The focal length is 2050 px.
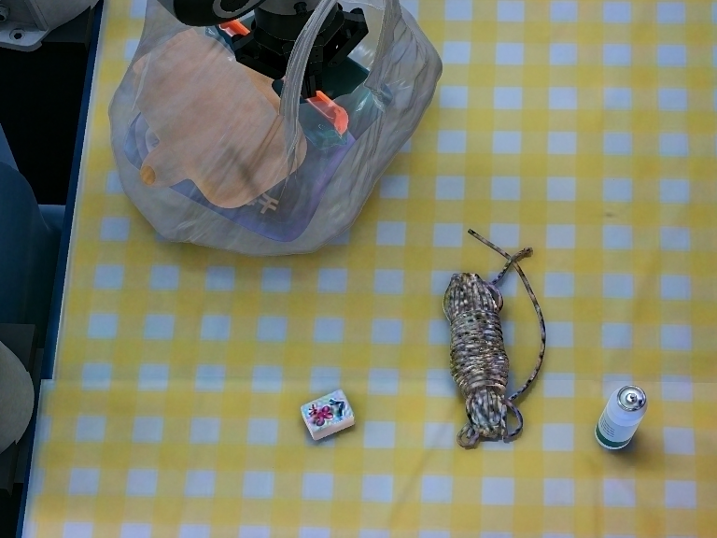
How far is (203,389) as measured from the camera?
1.931 m

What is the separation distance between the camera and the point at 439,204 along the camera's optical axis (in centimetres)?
201.6

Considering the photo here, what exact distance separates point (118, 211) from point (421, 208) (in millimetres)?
302

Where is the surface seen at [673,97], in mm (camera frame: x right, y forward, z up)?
(317, 2060, 172)

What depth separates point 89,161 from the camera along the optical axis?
206.6 centimetres

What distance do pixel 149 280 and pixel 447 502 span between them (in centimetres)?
37.3

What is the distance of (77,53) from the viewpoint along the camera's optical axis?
2161 mm

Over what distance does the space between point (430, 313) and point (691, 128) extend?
33.1 centimetres

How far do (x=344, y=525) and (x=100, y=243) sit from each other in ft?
1.275

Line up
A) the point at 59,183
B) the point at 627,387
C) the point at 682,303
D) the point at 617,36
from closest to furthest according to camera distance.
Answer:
the point at 627,387, the point at 682,303, the point at 617,36, the point at 59,183

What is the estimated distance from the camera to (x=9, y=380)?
1875 millimetres

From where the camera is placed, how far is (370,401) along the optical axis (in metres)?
1.914

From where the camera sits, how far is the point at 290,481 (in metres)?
1.879

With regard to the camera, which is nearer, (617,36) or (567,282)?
(567,282)

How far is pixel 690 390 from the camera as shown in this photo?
74.79 inches

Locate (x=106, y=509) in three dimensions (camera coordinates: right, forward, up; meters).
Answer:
(-0.231, 1.877, -0.221)

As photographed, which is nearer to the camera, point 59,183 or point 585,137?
point 585,137
